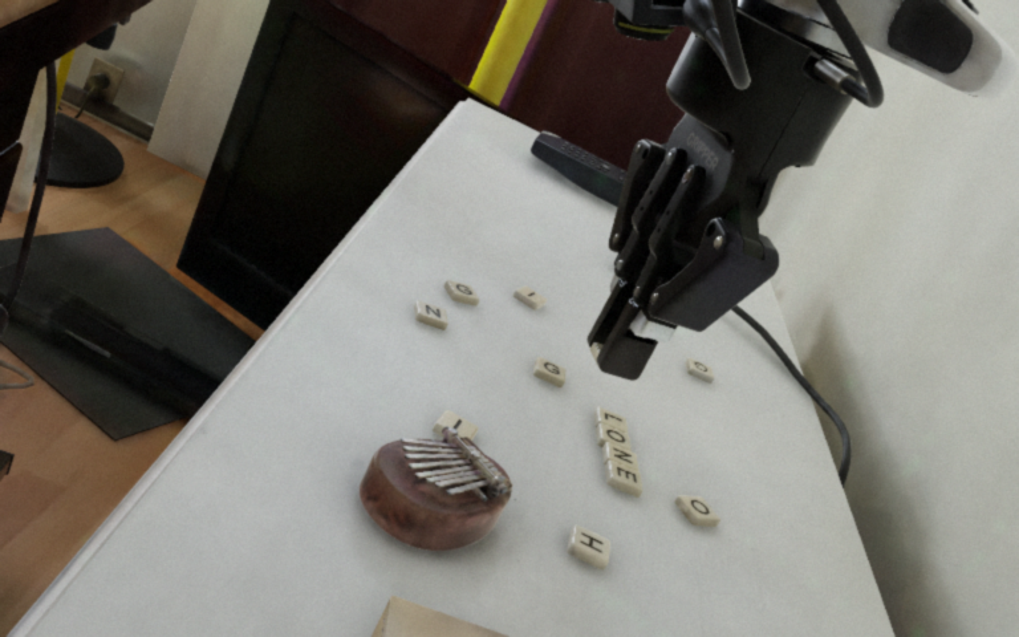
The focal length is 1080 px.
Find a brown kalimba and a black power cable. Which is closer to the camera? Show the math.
Brown kalimba: at (430, 514), depth ≈ 43.5 cm
Black power cable: at (751, 320), depth ≈ 87.9 cm
Compare the depths: 43.5 < 87.9
Closer: brown kalimba
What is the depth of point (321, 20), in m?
1.57
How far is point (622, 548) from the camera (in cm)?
51.4
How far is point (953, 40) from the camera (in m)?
0.40
